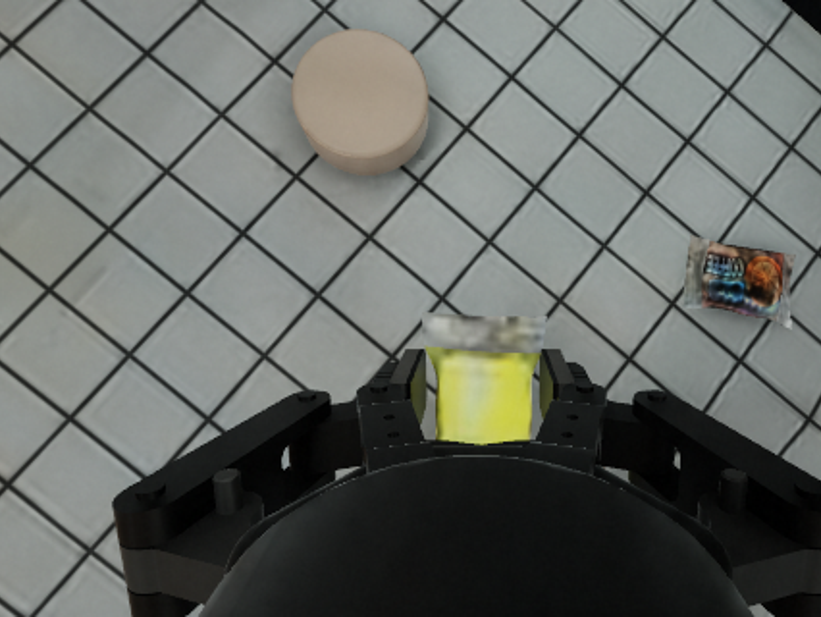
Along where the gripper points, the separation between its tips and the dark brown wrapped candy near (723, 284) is 0.101 metres.
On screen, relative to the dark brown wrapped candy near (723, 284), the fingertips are lower.
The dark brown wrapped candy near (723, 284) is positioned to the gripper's right.
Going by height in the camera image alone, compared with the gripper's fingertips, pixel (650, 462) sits lower.
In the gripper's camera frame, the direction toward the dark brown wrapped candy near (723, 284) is up.
